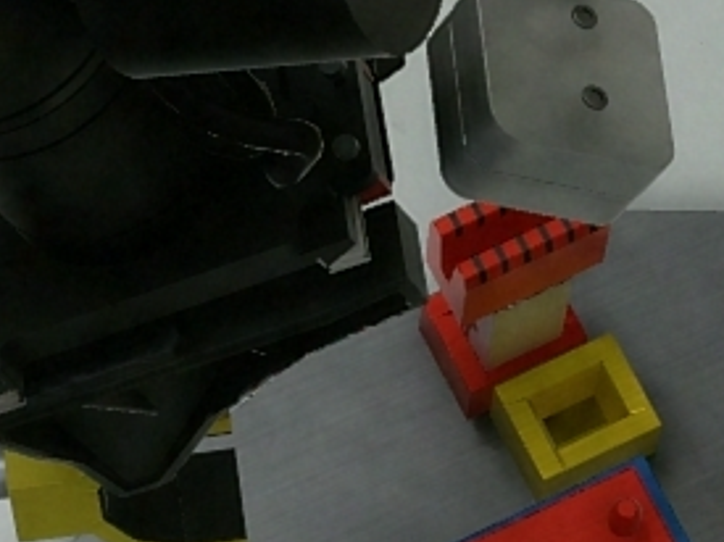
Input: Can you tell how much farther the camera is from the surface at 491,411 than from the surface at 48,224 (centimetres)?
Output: approx. 31.5 cm
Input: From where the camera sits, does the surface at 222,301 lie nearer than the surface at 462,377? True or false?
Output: true
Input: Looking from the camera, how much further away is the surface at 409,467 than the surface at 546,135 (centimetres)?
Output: approx. 33.0 cm
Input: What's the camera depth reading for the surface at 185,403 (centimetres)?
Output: approx. 119.8 cm
